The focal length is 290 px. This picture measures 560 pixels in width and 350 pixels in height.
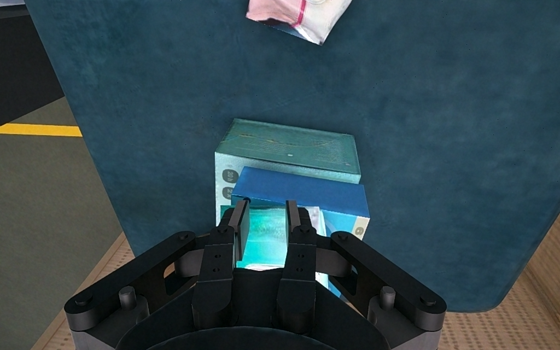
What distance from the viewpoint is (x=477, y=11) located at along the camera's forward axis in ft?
0.988

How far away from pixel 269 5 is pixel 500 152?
340 millimetres

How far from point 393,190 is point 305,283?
14.61 inches

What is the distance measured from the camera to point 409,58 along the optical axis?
0.333m

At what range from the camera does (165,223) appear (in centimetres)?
53.3

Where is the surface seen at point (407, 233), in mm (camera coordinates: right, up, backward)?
(206, -94, -478)

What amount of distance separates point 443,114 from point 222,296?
36.7cm

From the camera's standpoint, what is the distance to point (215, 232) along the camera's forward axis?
0.481 ft

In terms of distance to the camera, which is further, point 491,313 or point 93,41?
point 491,313

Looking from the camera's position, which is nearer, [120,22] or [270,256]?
[270,256]

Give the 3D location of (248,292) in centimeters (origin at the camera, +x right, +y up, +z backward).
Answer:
(-1.2, -4.3, -10.7)

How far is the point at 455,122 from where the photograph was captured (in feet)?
1.207

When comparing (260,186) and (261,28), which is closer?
(260,186)

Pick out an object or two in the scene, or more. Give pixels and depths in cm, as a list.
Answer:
- teal box [276,147]: 34.6 cm

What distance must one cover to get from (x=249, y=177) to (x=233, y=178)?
0.036 meters

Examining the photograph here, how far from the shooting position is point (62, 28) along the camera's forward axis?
36.1 centimetres

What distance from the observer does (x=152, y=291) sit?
0.399 ft

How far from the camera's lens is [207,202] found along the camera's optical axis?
1.613 ft
